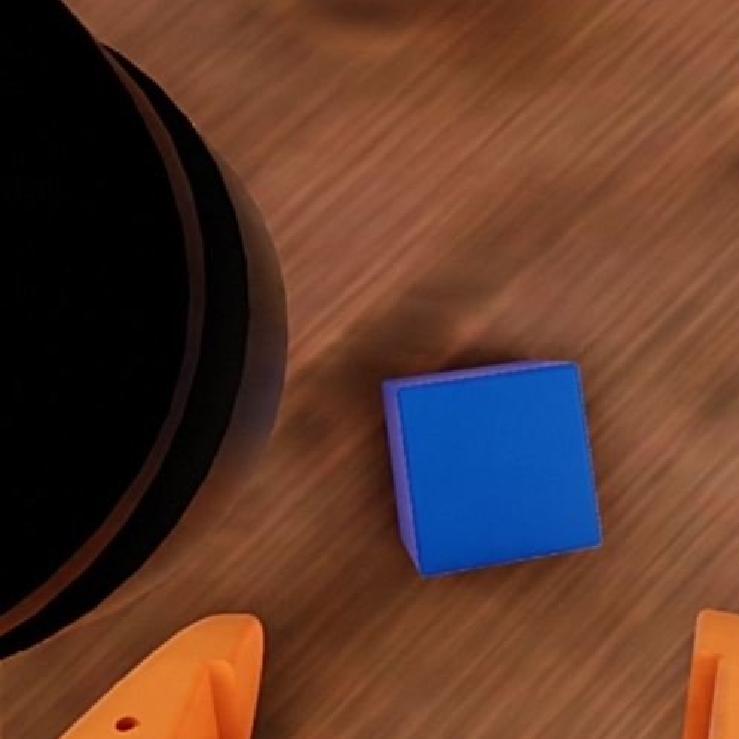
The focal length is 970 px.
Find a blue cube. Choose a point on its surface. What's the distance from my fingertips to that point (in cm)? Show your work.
Where the fingertips would meet: pixel (440, 626), depth ≈ 8.8 cm
Blue cube: pixel (460, 506), depth ≈ 9.8 cm
Forward = object depth - fingertip depth = 9.8 - 8.8 = 1.0 cm
Right of the fingertips ≈ 0.2 cm
Down from the fingertips ≈ -0.9 cm
Total distance = √(forward² + right² + down²) = √(1.0² + 0.2² + (-0.9)²) = 1.4 cm
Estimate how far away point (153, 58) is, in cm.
11.4
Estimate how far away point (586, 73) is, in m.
0.124
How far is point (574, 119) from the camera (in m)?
0.123
